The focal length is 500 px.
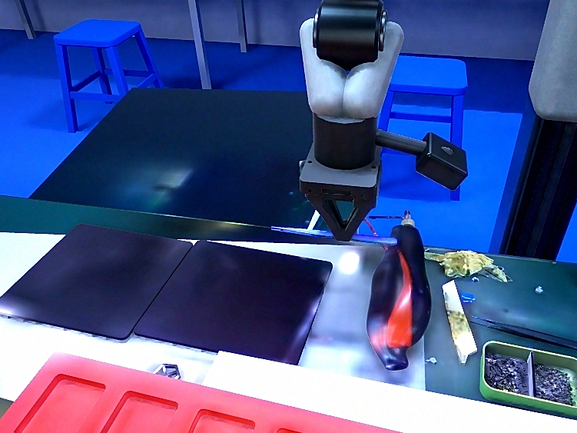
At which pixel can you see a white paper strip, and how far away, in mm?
[463, 333], 498 mm

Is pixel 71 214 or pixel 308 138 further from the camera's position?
pixel 308 138

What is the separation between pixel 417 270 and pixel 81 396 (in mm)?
343

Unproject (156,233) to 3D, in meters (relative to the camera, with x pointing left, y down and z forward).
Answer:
(0.170, 0.022, 0.663)

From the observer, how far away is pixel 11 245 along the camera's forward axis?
0.657 meters

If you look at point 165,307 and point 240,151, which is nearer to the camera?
point 165,307

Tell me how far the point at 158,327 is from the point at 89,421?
12.4cm

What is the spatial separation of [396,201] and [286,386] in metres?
1.577

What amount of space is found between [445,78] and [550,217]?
3.576 ft

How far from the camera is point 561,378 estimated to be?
44.9 cm

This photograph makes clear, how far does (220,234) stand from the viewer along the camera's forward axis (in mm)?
654

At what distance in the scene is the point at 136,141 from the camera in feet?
3.633

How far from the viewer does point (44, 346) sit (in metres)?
0.524

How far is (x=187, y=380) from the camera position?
48.0 centimetres

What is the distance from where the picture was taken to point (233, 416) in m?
0.410

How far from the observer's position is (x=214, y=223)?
2.211ft

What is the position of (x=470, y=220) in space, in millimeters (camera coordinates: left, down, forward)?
(-687, 14, 1833)

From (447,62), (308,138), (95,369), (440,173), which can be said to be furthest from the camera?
(447,62)
